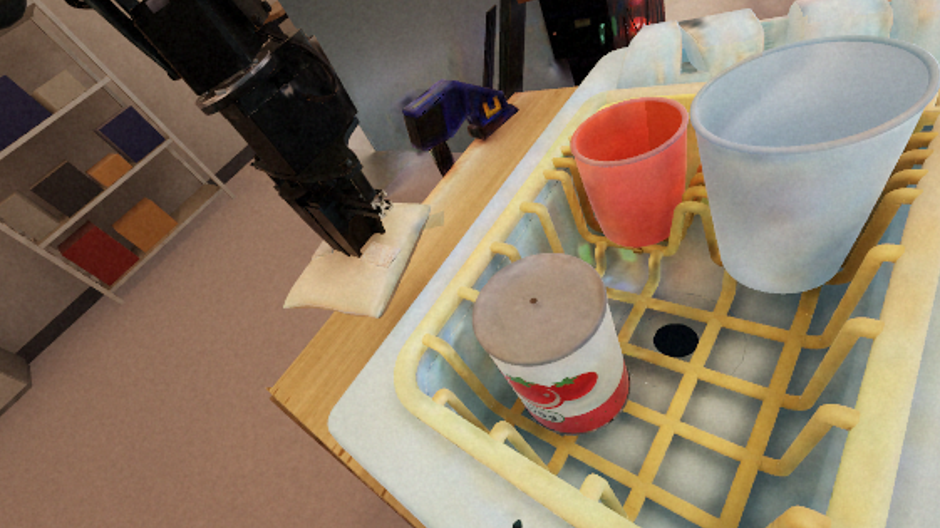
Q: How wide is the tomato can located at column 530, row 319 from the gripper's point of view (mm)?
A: 42 millimetres
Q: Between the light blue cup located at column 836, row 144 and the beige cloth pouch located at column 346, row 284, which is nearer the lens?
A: the light blue cup
